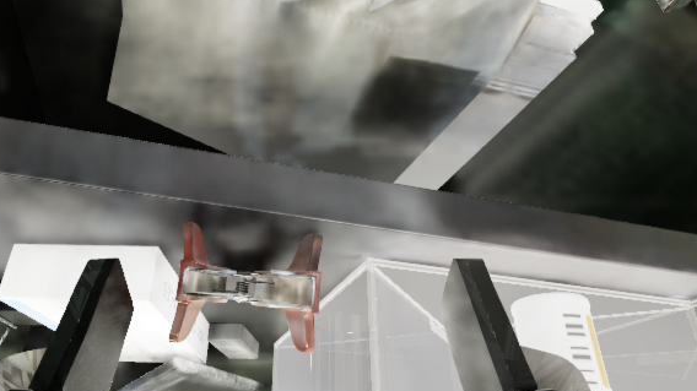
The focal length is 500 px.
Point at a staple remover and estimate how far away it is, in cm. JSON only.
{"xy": [282, 286], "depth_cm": 17.5}
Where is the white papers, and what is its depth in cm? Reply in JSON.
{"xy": [244, 22], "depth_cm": 46.2}
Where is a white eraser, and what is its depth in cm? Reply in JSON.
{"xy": [223, 335], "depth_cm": 26.9}
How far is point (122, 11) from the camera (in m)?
0.54
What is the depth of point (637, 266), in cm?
18.8
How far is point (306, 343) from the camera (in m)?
0.15
